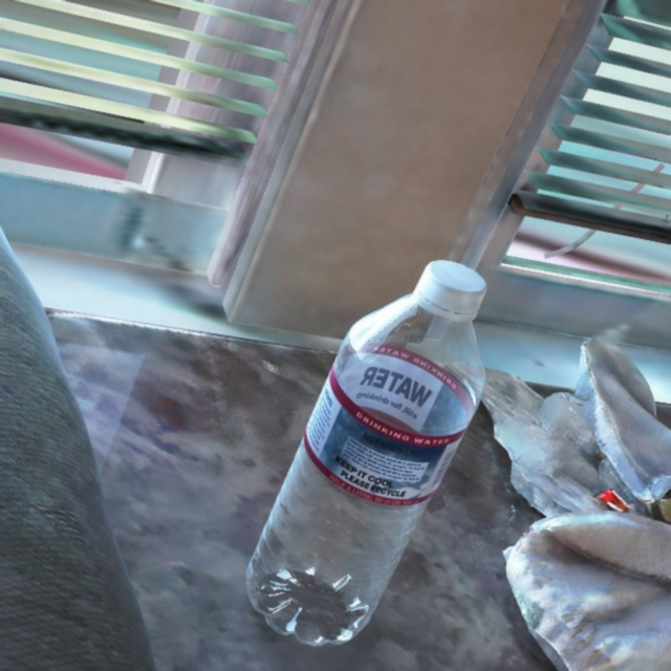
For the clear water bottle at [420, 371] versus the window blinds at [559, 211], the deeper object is the window blinds.
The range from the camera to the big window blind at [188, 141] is 100 cm.
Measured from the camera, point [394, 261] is 105 cm away.
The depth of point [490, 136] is 100 cm.
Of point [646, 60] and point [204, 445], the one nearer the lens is point [204, 445].
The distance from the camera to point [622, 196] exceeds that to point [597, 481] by 16 cm.
